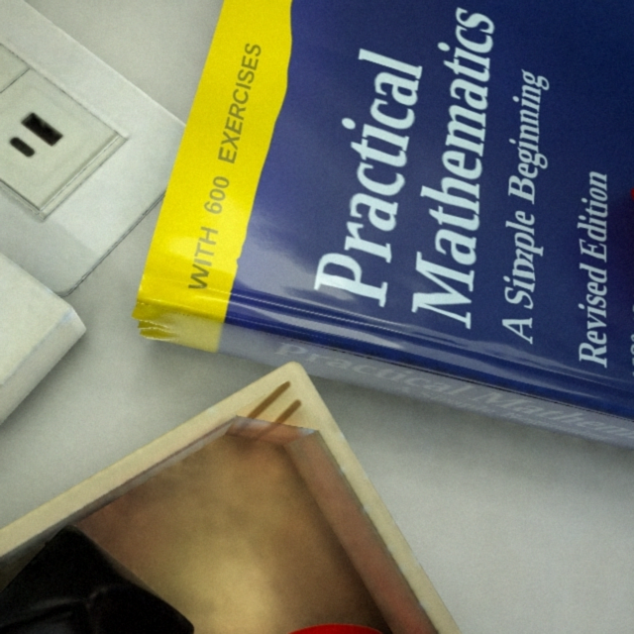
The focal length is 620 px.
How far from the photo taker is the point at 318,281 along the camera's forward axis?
0.545 ft

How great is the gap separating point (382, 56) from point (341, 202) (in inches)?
2.11

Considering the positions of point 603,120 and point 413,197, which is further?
point 603,120

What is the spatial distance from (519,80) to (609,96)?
0.110ft

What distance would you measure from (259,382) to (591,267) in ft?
0.365

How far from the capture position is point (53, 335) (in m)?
0.173

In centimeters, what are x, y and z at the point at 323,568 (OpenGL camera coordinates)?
(0.2, -7.7, -18.9)

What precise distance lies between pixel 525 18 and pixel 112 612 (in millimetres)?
217

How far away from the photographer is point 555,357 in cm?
17.6

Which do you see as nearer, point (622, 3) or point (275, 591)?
point (275, 591)

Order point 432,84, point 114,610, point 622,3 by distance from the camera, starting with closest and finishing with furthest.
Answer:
point 114,610
point 432,84
point 622,3

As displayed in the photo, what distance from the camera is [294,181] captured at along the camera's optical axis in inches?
6.83

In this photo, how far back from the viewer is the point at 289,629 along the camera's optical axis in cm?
18.3

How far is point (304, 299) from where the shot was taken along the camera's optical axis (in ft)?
0.537

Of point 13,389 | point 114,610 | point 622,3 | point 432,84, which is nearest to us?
point 114,610

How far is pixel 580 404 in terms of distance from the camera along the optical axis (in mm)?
175

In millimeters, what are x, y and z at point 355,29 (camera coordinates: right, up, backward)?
(12, 90, -193)

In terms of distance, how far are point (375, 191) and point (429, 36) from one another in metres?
0.061

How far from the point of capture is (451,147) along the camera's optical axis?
0.618ft

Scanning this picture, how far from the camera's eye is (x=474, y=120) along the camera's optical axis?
0.634 feet

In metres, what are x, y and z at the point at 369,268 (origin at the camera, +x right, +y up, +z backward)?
(0.015, 0.013, -0.171)

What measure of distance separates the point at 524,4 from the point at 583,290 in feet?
0.336

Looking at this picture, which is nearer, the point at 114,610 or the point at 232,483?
the point at 114,610
